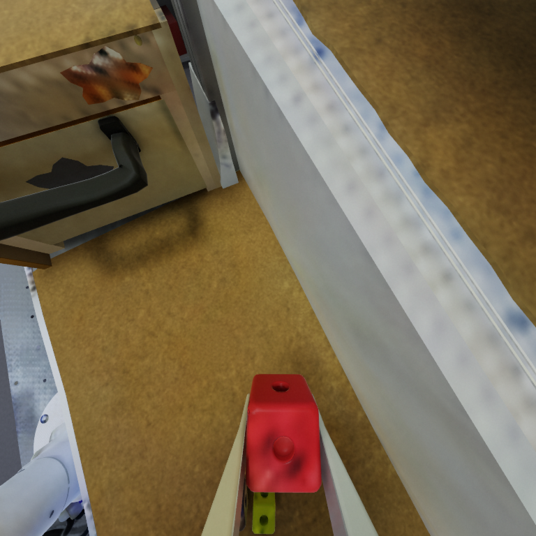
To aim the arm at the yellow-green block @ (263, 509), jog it 1.4 cm left and 30.4 cm down.
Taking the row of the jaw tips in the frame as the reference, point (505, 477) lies below it.
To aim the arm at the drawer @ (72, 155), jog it 26.8 cm left and 18.1 cm up.
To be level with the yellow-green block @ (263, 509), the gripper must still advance 4.9 cm.
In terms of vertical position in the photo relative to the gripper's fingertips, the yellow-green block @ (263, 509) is further down.
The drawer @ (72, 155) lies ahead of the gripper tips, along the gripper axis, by 18.4 cm.
